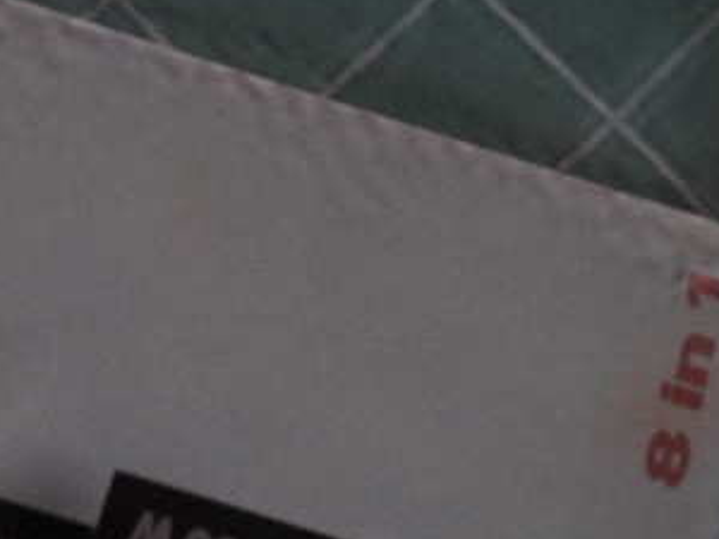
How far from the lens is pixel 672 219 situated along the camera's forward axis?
691 mm

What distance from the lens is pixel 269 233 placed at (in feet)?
2.260

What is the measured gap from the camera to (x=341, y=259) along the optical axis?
68.8 cm

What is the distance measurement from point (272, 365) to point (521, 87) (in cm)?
8.1

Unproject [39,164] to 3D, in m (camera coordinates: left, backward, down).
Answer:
(0.052, -0.690, -0.017)

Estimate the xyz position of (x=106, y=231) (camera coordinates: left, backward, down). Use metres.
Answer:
(0.041, -0.688, -0.006)

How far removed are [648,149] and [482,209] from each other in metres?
0.053

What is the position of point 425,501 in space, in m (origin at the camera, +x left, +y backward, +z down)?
(-0.011, -0.679, 0.037)

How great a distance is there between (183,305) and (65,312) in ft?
0.062

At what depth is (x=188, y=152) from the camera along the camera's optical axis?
691 millimetres

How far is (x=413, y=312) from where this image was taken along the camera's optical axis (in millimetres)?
686

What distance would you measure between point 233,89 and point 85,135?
0.99 inches

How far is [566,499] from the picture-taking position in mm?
680

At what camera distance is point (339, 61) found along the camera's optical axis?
734mm

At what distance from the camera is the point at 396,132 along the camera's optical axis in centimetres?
69.3

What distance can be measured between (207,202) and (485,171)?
0.149 feet

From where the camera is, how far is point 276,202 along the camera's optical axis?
27.16 inches

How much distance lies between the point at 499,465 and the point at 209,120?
7.4 centimetres
